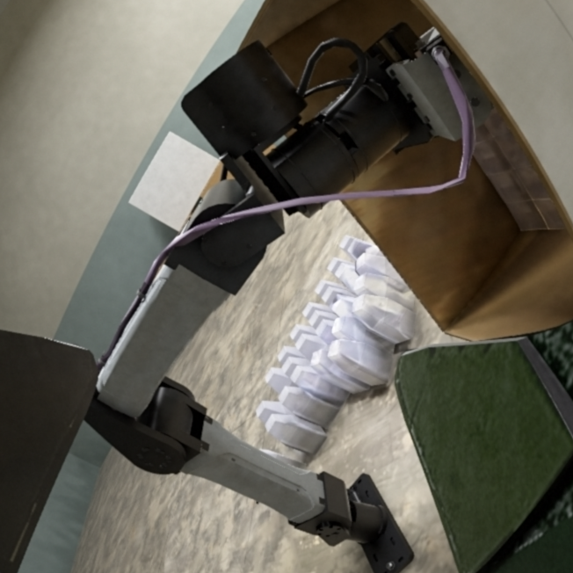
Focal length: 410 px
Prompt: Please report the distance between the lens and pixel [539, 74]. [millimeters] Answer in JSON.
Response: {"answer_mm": 180}

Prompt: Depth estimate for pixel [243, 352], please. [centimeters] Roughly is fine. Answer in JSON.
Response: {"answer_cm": 161}

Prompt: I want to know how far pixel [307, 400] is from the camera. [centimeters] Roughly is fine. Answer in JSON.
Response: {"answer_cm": 81}

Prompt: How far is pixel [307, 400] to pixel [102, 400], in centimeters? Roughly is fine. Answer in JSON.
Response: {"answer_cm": 51}

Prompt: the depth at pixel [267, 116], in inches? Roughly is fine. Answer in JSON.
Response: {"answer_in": 10}

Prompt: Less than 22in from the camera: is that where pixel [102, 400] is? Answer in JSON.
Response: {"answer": true}

